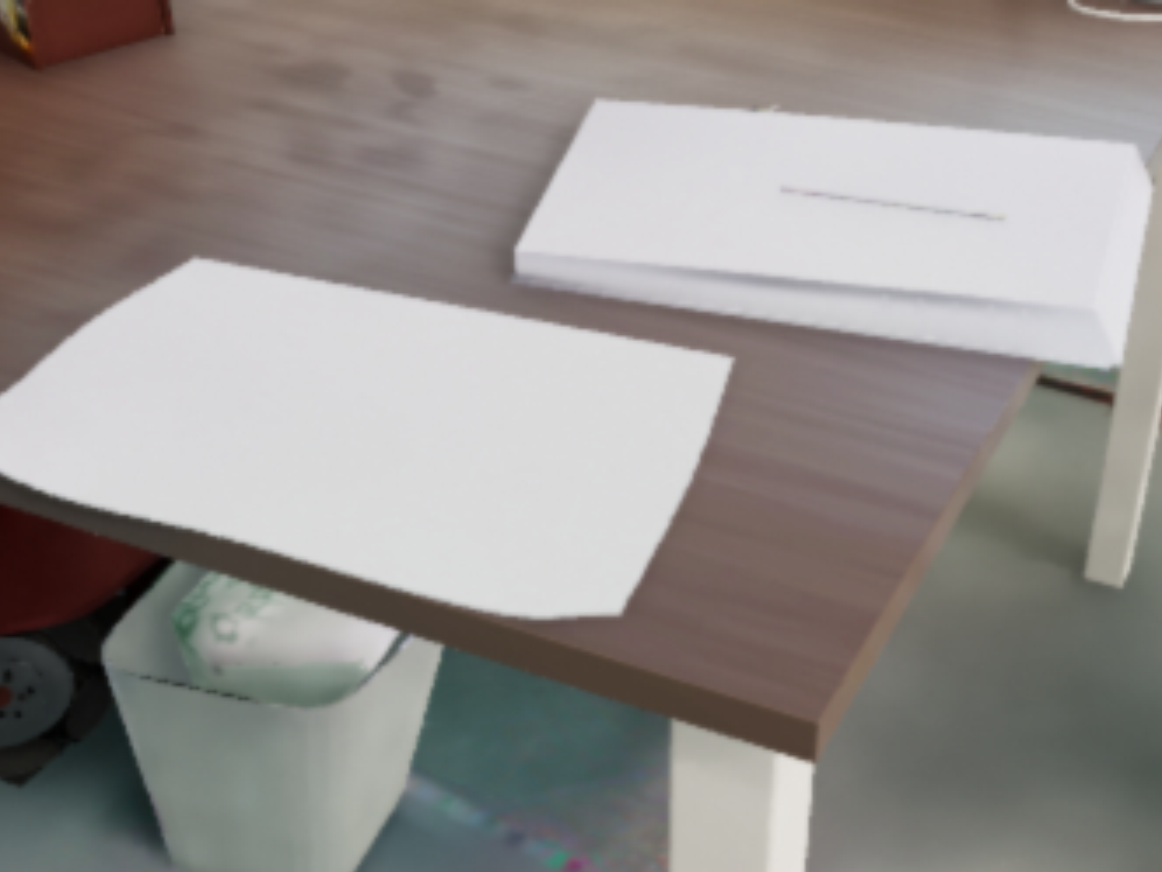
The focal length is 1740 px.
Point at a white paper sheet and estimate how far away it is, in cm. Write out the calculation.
Pixel: (526, 450)
Opposite edges: (25, 375), (682, 498)
Size in pixels = sqrt((682 - 25)**2 + (498 - 375)**2) = 668 px
True size ~ 31.7 cm
Distance from the camera = focal length * true size / size in pixels = 1740 * 31.7 / 668 = 82.6 cm
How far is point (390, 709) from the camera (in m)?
1.467
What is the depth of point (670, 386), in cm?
84.8
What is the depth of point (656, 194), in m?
0.977
